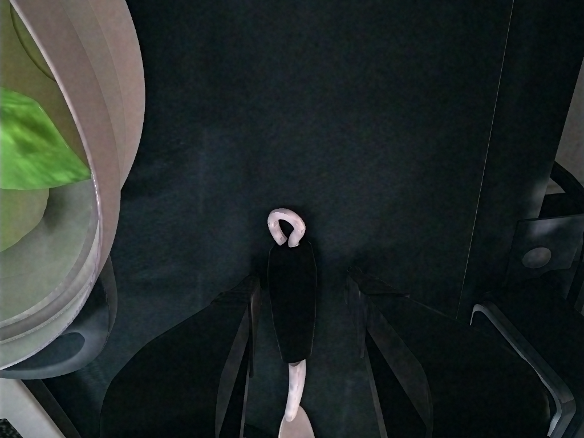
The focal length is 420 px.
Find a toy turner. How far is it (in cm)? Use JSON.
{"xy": [299, 318], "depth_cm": 15.2}
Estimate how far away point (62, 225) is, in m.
0.121
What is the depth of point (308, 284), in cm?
14.3
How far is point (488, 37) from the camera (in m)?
0.103
